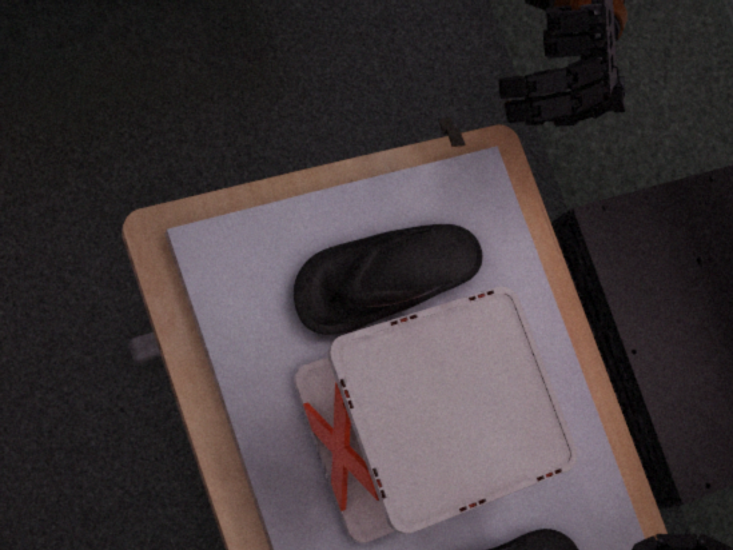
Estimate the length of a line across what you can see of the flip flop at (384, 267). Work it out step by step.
Physical size ≈ 11.0 cm
Opposite edges: (373, 235), (399, 312)
Size in the image = √((399 − 373)² + (312 − 235)²) = 81 px
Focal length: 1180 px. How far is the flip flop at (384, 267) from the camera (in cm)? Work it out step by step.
Depth = focal length × physical size ÷ size in the image = 1180 × 11.0 ÷ 81 = 160.2 cm
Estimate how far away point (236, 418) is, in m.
1.485
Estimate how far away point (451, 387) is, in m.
1.412
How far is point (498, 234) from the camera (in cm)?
168.2
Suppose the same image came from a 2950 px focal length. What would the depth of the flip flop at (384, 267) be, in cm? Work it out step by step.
Depth = focal length × physical size ÷ size in the image = 2950 × 11.0 ÷ 81 = 400.6 cm
